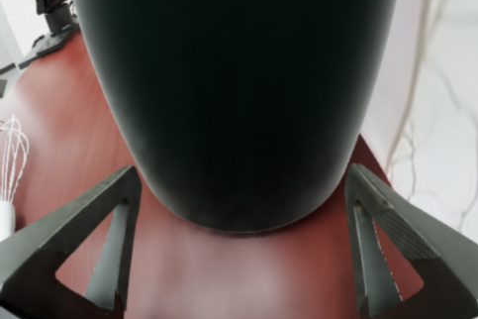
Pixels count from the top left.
Q1. What is the remaining forward travel for the fingers to reach pixel (60,64)? [cm] Just the number.
A1. 26.0

Q2. The gripper needs to line up with pixel (301,210); what side-to-side move does that take? [cm] Just the number. Count right as positive.
A2. +3.2

Q3. Robot self-check: advance 10 cm in gripper direction; still short of pixel (35,88)? Answer yes or no.
A3. yes

Q4. quick check: pixel (35,88) left or right of the tool tip
A4. left

Q5. What is the remaining forward travel for the fingers to reach pixel (301,210)? [cm] Just the number.
A5. 0.8

